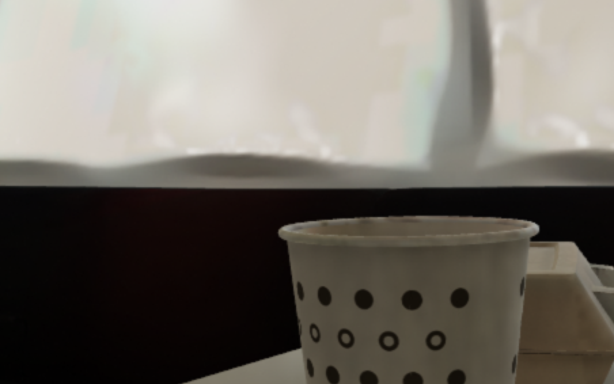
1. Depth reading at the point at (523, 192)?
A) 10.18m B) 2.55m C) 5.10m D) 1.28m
D)
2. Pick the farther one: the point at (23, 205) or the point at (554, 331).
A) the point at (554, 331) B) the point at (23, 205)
B)
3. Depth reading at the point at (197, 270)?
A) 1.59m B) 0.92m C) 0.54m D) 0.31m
A)
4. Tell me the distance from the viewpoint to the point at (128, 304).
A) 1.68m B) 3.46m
A)
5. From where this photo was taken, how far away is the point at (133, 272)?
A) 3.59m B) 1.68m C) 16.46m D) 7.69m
B)
